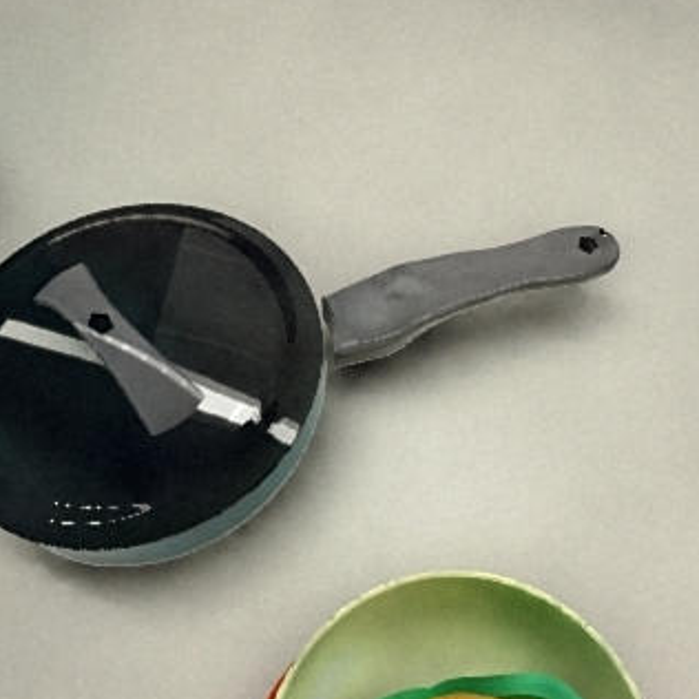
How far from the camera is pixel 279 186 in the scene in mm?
249

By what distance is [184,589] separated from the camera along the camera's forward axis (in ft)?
0.550

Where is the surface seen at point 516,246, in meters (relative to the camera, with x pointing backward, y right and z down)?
(-0.192, 0.054, -0.030)

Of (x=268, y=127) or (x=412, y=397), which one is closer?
(x=412, y=397)

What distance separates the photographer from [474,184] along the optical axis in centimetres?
23.9

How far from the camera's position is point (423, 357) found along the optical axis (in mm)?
201

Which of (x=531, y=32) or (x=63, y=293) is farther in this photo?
(x=531, y=32)

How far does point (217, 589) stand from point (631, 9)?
29.4 cm

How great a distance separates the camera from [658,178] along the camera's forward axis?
0.231m

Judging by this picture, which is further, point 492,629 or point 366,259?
point 366,259

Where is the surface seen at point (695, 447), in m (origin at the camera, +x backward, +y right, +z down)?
(-0.172, 0.111, 0.032)

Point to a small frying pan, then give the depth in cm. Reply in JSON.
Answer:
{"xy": [385, 310], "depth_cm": 18.7}

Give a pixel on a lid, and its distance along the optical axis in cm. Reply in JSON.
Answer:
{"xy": [98, 363], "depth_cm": 16.9}

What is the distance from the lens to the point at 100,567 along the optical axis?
17.5 centimetres

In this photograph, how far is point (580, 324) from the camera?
201 millimetres

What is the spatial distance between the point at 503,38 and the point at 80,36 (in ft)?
0.611

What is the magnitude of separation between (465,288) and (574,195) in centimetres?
7.9

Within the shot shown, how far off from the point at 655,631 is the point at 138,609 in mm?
153

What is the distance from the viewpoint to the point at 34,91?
0.960ft
